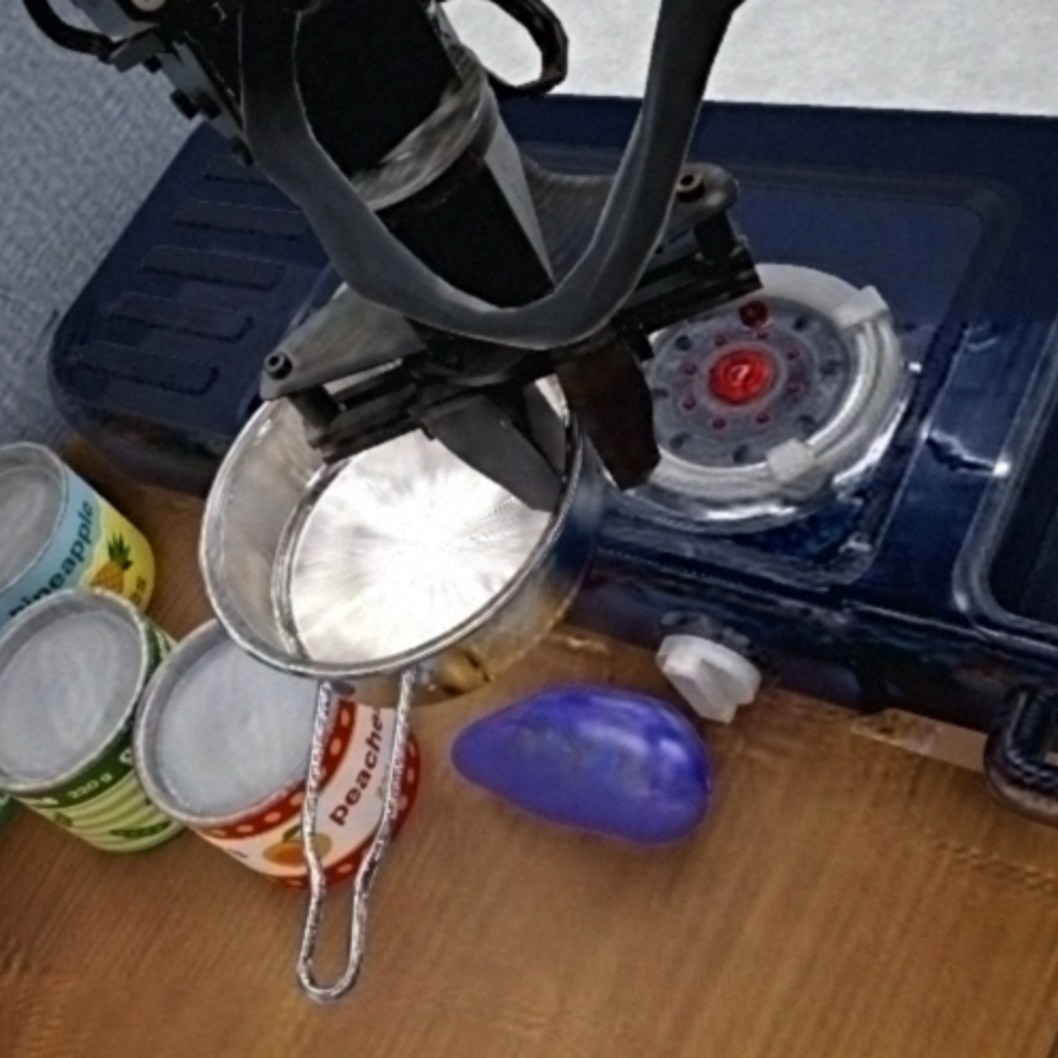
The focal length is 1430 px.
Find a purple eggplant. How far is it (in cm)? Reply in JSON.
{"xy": [626, 743], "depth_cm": 36.3}
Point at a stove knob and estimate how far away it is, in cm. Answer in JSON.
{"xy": [711, 692], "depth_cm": 38.1}
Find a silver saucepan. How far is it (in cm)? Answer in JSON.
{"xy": [423, 591], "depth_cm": 34.6}
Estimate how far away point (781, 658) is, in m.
0.373
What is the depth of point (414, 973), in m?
0.396
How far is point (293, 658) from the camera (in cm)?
31.5
